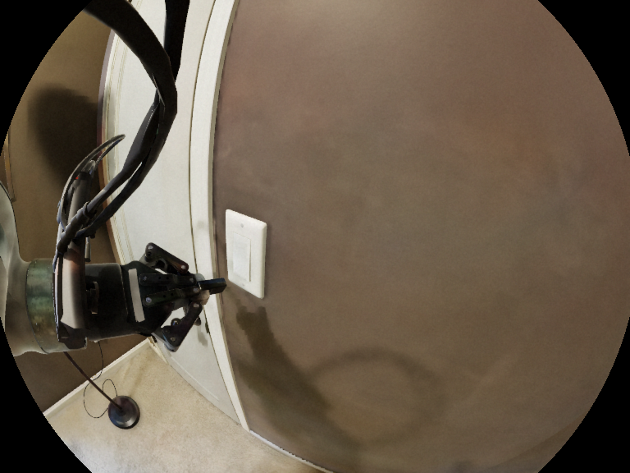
Does the floor lamp at (134, 412) lie farther from the camera than the surface at (484, 156)?
A: Yes
B: No
A: Yes
Does the surface at (139, 347) lie farther from the camera than the surface at (335, 14)?
A: No
B: Yes
B: Yes
Does the surface at (234, 302) lie farther from the camera than the surface at (344, 59)?
A: Yes
B: No
A: Yes
Does the surface at (286, 201) lie farther from the camera than the surface at (322, 377)?
A: No
B: Yes
A: No
